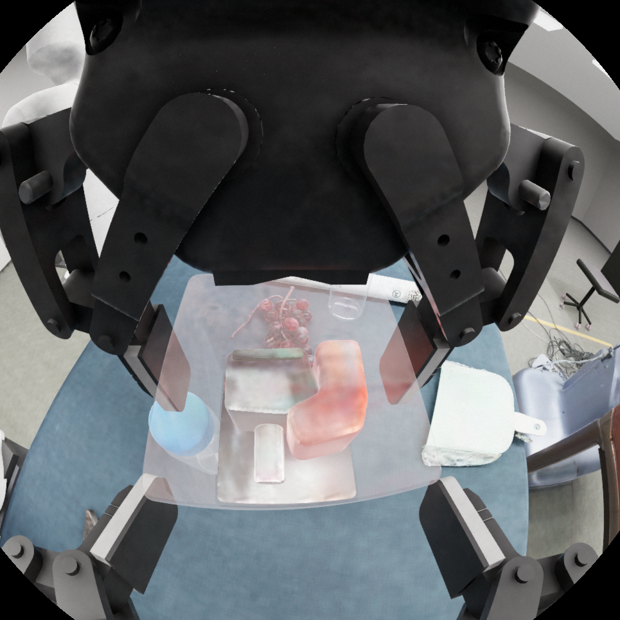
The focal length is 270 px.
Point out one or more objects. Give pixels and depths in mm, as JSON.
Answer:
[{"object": "dustpan", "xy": [479, 407], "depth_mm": 286}, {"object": "clear box", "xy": [259, 425], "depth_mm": 66}]

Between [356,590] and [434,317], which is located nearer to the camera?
[434,317]

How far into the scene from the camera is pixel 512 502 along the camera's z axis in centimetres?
21.4

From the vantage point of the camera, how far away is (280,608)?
0.14 meters

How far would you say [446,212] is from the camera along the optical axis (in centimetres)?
3.7

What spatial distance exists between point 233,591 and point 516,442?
1.347 feet

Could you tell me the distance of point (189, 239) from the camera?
0.138 ft

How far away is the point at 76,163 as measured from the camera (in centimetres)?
3.5

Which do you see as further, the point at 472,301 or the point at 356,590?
the point at 356,590

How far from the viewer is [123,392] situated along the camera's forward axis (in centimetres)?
28.8

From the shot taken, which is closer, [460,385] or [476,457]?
[476,457]

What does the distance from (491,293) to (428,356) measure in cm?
2.8

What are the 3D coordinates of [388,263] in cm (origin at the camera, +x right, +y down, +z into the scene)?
(1.6, -0.9, 5.1)

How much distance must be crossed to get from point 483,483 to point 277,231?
383mm

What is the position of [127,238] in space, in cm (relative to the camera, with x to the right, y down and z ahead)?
(-2.9, -1.1, 3.4)

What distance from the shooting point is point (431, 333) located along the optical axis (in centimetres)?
7.6

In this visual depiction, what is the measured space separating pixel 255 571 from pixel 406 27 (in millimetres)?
346

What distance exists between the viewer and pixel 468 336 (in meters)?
0.07
